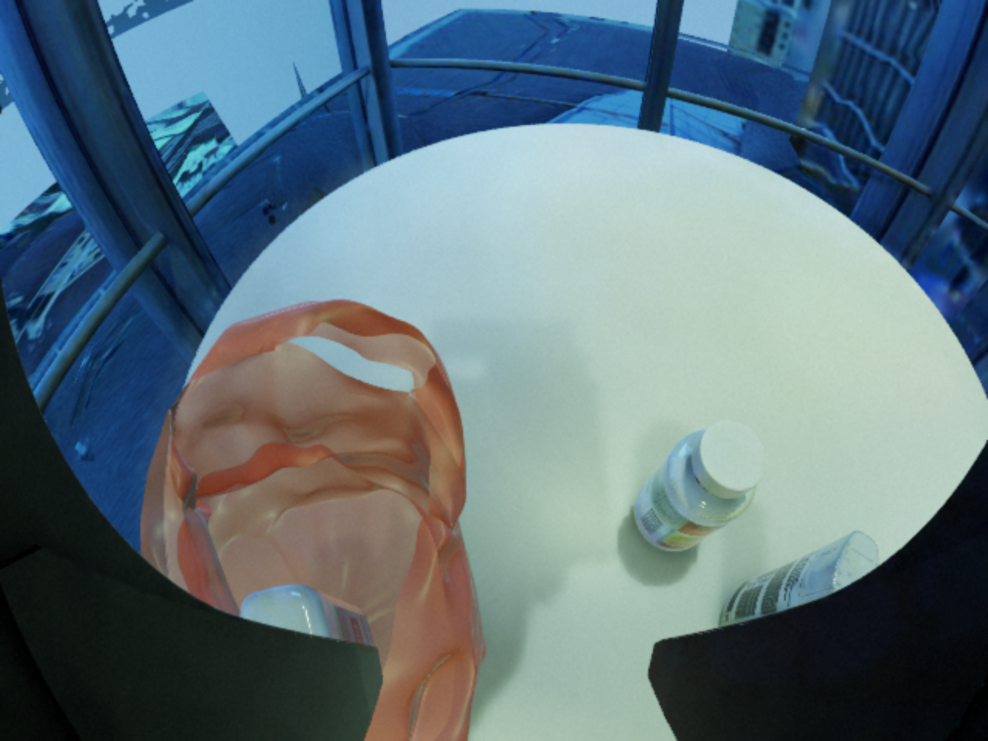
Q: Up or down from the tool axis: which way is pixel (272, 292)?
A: up
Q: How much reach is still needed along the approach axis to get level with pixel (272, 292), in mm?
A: 326 millimetres
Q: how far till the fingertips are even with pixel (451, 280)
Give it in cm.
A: 33.2 centimetres
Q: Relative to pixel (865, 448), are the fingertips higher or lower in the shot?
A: lower
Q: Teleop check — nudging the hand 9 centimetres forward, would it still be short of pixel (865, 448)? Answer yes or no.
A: yes
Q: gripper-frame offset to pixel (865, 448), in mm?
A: right by 323 millimetres, down by 22 millimetres and forward by 212 millimetres
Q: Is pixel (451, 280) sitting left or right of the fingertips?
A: left
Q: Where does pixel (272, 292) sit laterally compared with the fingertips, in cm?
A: left by 22.1 centimetres
